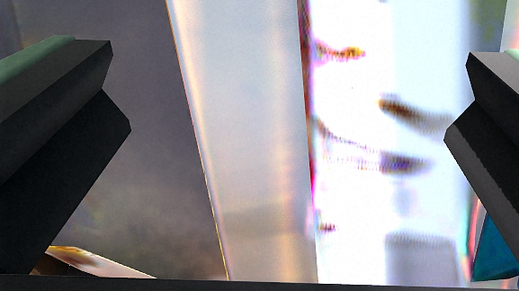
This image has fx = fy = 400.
fingertips to pixel (469, 22) - 0.188 m
sideways alignment to pixel (437, 257) - right 0.091 m
claw tip to pixel (436, 249) distance - 0.181 m
